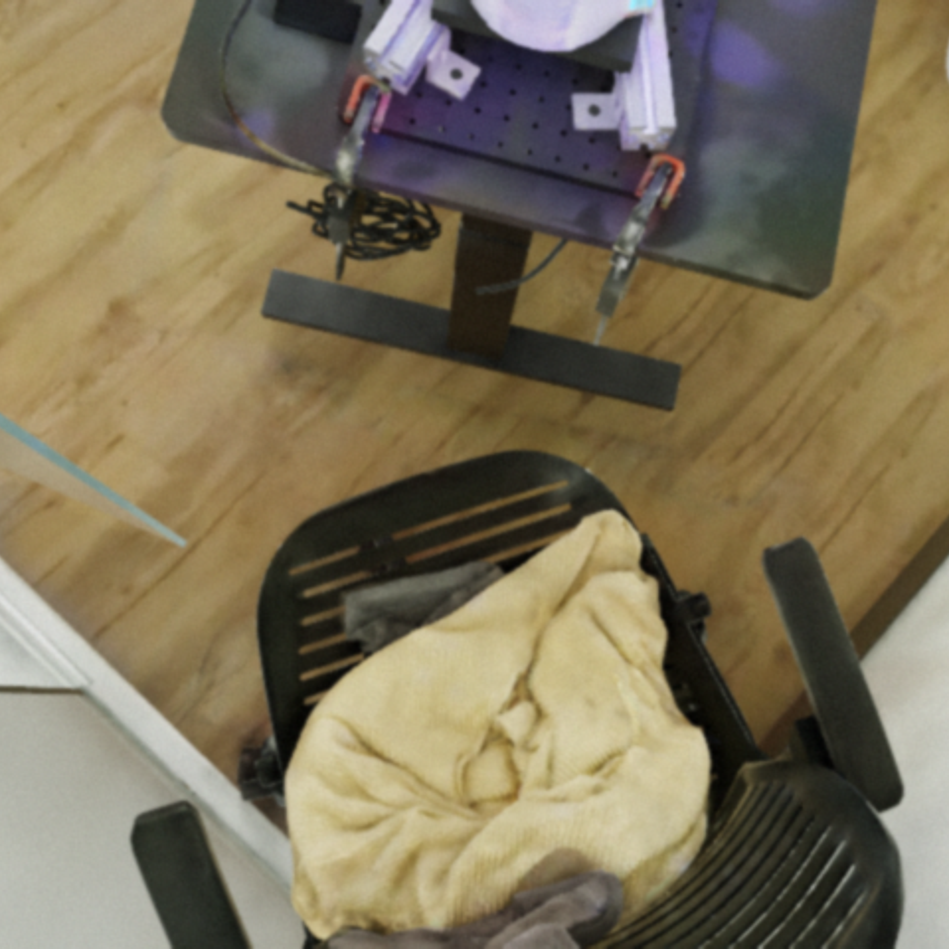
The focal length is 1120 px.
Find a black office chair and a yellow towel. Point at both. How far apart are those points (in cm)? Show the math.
Black office chair: at (758, 789), depth ≈ 100.5 cm
Yellow towel: at (509, 750), depth ≈ 107.9 cm
Difference in the image plane ≈ 22.9 cm
Depth difference = 107.9 − 100.5 = 7.4 cm
Distance = √(difference in the image plane² + depth difference²) = √(22.9² + 7.4²) = 24.1 cm
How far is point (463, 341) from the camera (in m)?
1.57
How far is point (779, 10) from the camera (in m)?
1.04
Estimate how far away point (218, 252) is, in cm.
168.6
